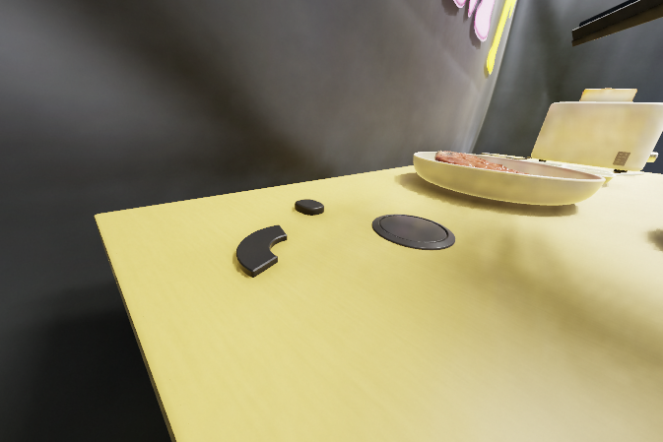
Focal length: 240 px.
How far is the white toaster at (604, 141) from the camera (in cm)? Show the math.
Physical size: about 16.3 cm
Edge pixels: (604, 102), (604, 167)
Size in the image = 167 - 102 = 65 px
Depth = focal length * physical size / size in the image = 240 * 16.3 / 65 = 60.2 cm
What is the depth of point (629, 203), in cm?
31.0
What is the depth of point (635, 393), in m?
0.070
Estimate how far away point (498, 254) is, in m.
0.146
